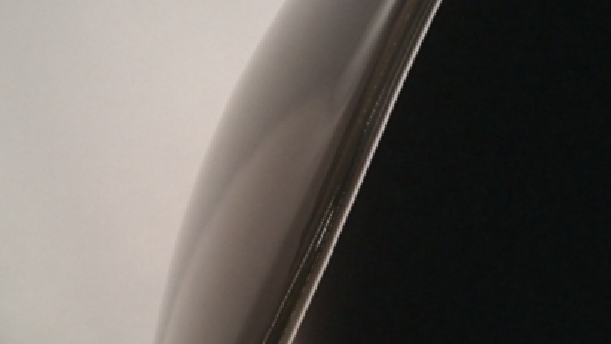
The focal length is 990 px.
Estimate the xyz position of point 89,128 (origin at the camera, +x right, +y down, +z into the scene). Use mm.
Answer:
(-160, -32, 728)

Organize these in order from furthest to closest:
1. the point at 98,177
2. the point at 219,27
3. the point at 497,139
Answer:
the point at 98,177 > the point at 219,27 > the point at 497,139

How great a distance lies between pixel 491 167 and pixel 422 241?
13mm

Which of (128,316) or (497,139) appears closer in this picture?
(497,139)

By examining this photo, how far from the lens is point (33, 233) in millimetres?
776

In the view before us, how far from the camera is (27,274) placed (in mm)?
789

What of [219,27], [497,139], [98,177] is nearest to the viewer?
[497,139]

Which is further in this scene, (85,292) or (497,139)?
(85,292)

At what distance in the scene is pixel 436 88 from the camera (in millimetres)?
129

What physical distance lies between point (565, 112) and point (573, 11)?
0.046ft

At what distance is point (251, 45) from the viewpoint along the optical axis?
0.65 meters

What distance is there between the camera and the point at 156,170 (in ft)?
2.33

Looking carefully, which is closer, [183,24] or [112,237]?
[183,24]

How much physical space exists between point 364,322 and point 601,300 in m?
0.04

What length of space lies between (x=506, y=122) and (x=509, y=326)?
24 millimetres

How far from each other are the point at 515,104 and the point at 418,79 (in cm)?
2.2

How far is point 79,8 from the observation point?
0.71 meters

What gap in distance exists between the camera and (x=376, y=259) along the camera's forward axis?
127 millimetres

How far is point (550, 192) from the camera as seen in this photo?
10.6cm

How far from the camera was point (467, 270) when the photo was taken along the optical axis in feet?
0.37

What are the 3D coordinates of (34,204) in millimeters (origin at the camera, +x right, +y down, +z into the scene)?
(-213, 26, 769)

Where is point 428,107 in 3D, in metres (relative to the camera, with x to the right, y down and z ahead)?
(0.016, -0.008, 0.128)
